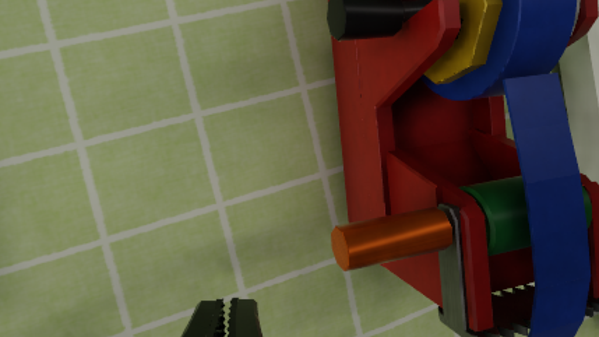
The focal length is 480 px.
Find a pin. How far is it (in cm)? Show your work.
Pixel: (418, 224)
Edges: (332, 250), (452, 226)
Size in the image = sqrt((452 - 332)**2 + (250 - 226)**2) = 122 px
Real size ~ 3.6 cm
Depth = focal length * real size / size in the image = 480 * 3.6 / 122 = 14.2 cm
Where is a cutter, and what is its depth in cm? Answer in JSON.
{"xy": [503, 308], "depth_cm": 15.6}
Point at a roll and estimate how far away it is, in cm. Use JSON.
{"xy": [542, 27], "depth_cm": 13.6}
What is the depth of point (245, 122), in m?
0.21
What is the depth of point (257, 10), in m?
0.21
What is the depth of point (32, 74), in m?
0.18
